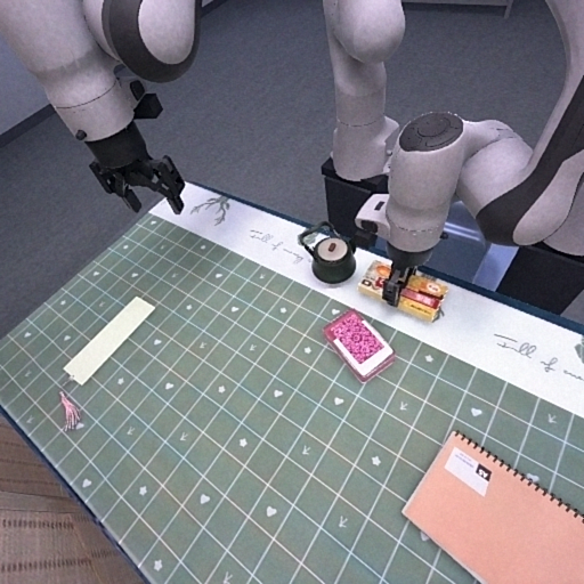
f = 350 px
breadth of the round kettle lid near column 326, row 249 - 0.057 m
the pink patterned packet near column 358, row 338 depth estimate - 0.645 m
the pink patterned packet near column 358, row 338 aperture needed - 0.057 m
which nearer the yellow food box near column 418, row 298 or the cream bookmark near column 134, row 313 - the yellow food box
